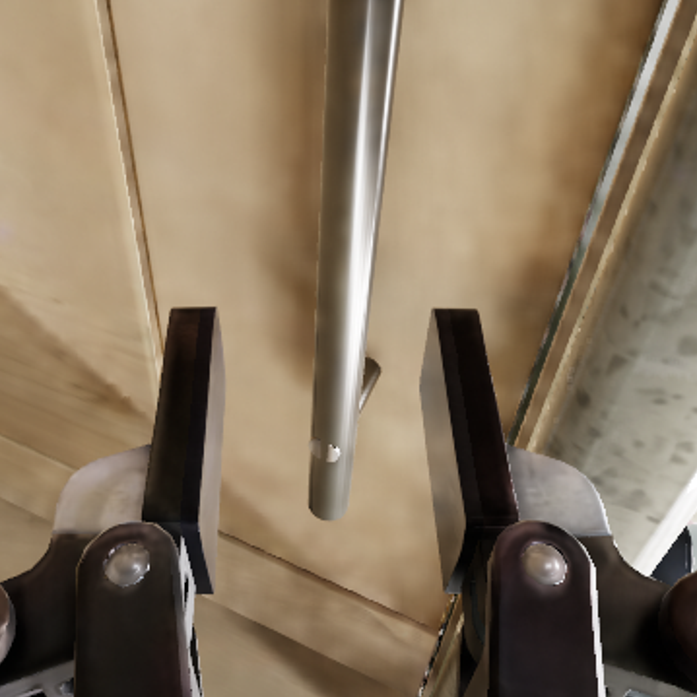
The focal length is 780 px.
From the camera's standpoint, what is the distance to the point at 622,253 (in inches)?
5.42

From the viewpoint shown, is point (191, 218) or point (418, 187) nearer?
point (418, 187)

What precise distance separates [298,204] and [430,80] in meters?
0.05

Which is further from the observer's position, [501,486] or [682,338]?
[682,338]

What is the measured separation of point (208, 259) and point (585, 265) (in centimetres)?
10.5

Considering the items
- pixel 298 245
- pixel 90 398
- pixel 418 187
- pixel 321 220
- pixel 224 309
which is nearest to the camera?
pixel 321 220

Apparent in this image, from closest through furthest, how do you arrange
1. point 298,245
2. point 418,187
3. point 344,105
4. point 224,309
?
point 344,105 < point 418,187 < point 298,245 < point 224,309

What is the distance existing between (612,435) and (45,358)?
0.23m

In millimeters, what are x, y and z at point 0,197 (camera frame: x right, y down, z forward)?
(-112, -49, 243)

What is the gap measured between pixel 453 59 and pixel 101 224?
12.6 cm

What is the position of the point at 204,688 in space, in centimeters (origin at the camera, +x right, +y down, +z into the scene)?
(-6.9, 16.2, 38.2)

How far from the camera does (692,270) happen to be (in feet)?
0.42

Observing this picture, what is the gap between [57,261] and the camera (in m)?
0.26

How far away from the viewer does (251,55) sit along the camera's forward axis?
0.17 metres

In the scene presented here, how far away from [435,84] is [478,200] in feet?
0.09

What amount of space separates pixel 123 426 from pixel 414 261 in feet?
0.56

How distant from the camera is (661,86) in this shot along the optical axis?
0.467 ft

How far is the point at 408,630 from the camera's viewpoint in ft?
1.11

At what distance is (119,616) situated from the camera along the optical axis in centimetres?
8.6

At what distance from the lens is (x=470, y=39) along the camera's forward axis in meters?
0.15

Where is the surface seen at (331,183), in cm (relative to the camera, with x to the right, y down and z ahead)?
(-0.3, -3.1, 14.5)

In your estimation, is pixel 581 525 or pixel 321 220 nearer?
pixel 581 525

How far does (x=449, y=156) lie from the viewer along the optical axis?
0.555ft
